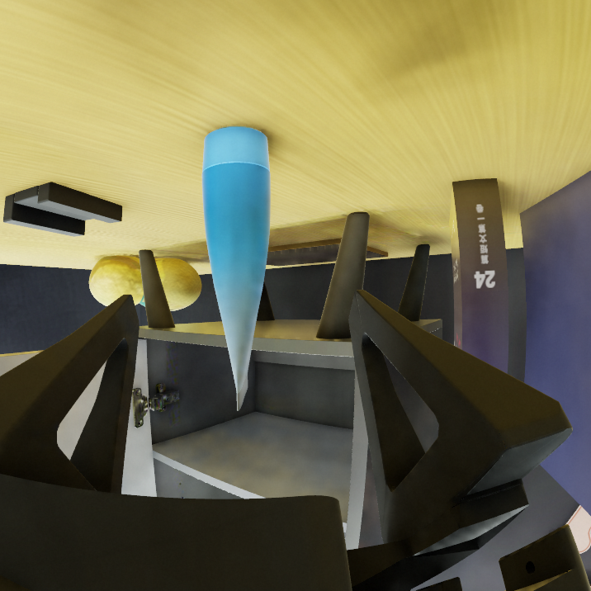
[INFO] the black holder near [22, 210] separation from fingertips: 0.22 m
[INFO] jaw tip to the dark book near [484, 213] distance: 0.21 m
[INFO] jaw tips to the spot at pixel [171, 217] forward along the approach axis: 0.23 m
